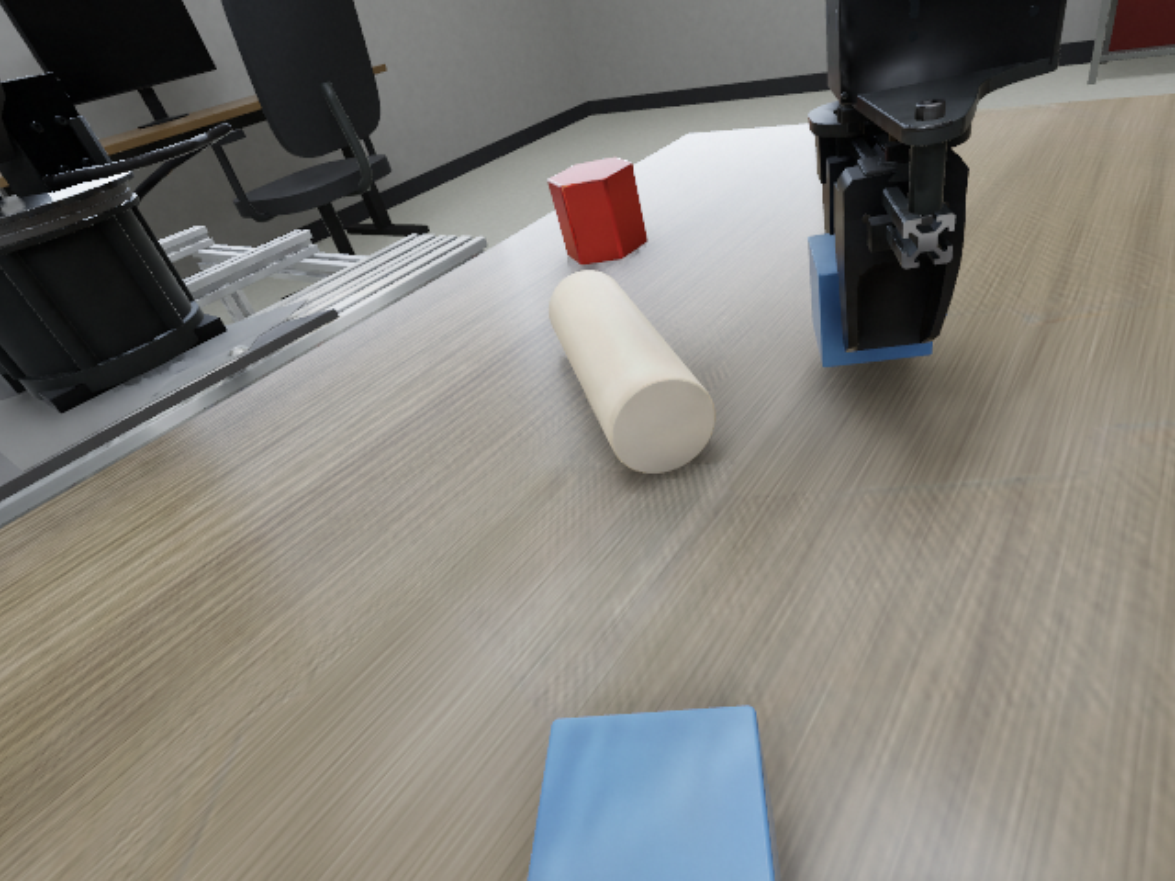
### Edge to edge, how wide is the red hexagonal block seen at (x=593, y=188) (mm)?
43

